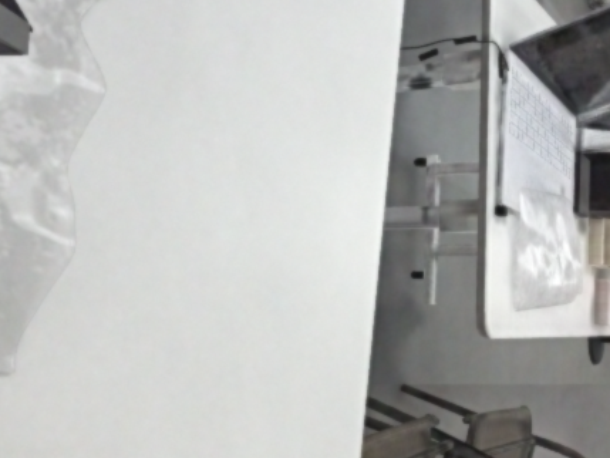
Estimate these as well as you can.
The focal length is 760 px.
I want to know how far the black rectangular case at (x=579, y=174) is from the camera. 148.1 cm, roughly.
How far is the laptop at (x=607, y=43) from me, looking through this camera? Its depth is about 119.7 cm.
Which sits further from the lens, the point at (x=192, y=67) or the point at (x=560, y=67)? The point at (x=560, y=67) is the farther one.
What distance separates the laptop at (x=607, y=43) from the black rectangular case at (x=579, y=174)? That's roughly 34.7 cm.
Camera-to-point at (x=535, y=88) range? Depth: 127.6 cm.
